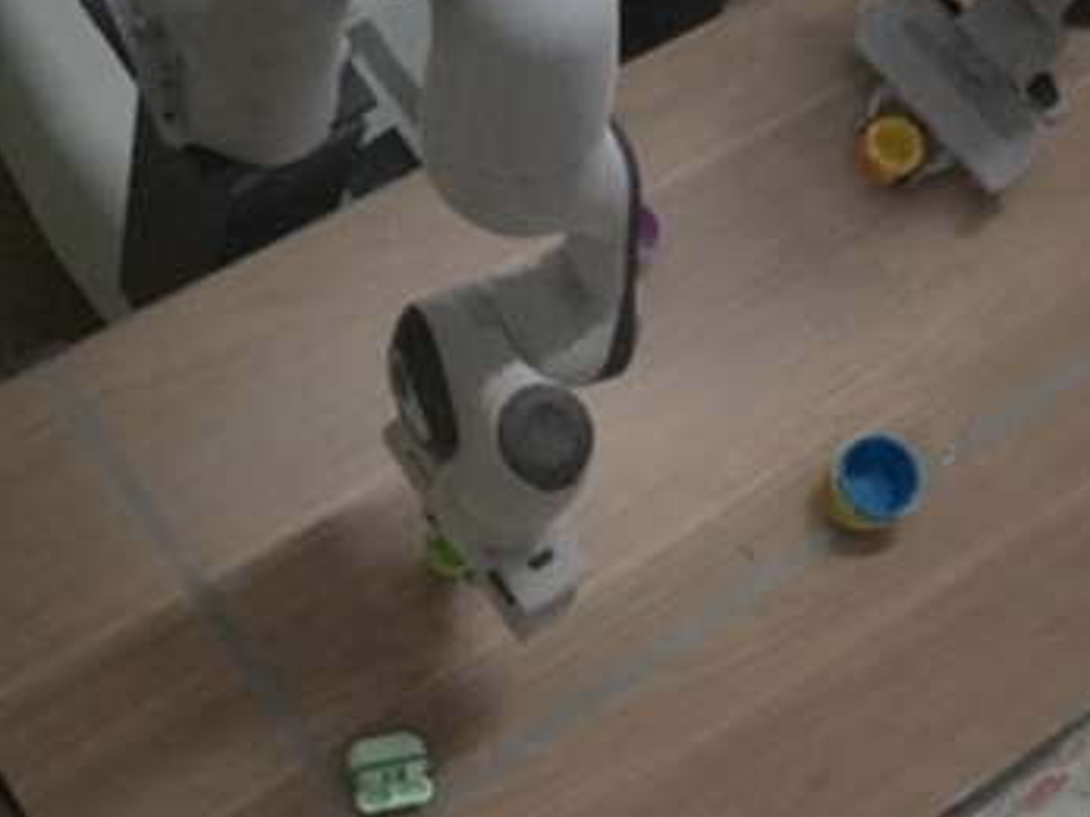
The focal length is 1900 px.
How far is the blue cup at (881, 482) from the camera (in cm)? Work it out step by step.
Actual size ≈ 7.7 cm
Edges: (858, 436), (898, 516)
Size in the image = √((898 - 858)² + (516 - 436)²) = 89 px
Distance from the camera = focal length × actual size / size in the image = 1900 × 7.7 / 89 = 164.4 cm
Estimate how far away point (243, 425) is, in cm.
156.3
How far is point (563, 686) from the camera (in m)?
1.582
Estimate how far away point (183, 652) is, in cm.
151.4
